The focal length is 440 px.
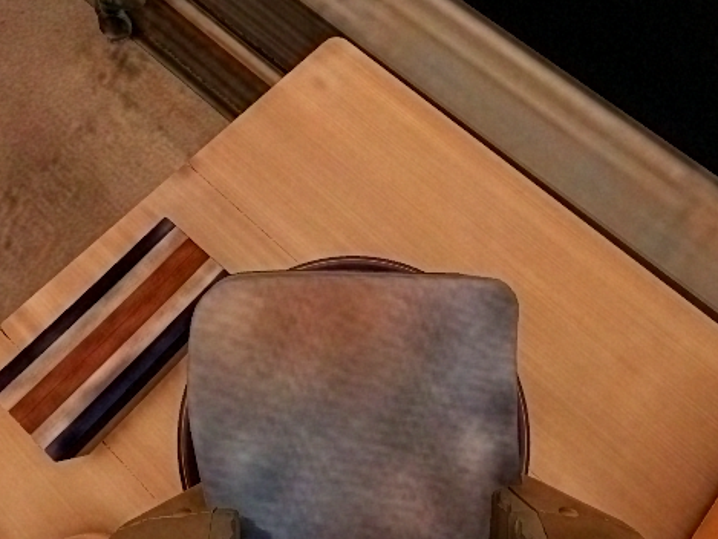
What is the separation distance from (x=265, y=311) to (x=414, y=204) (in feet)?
0.736

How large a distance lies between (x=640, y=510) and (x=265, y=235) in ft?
0.891

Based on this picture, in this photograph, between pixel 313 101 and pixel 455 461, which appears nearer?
pixel 455 461

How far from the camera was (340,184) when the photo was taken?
0.294 metres

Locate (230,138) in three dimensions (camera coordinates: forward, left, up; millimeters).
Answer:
(301, 88, 90)

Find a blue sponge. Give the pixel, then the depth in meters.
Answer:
[317,472], 0.084 meters

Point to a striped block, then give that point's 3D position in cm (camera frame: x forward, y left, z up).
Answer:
(155,316), at (23.4, 11.0, -2.5)

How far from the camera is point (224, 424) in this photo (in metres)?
0.080

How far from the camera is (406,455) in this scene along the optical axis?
0.088 m

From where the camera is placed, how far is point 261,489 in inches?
3.24

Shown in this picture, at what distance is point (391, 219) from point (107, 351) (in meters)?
0.181

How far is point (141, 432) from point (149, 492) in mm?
32

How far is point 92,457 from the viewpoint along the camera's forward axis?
242 millimetres

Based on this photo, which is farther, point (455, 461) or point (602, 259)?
point (602, 259)

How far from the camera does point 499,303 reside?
89 millimetres

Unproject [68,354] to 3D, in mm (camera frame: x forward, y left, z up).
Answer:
(228, 153, -45)

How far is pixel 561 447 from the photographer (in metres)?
0.252

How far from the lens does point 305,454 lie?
0.274 feet
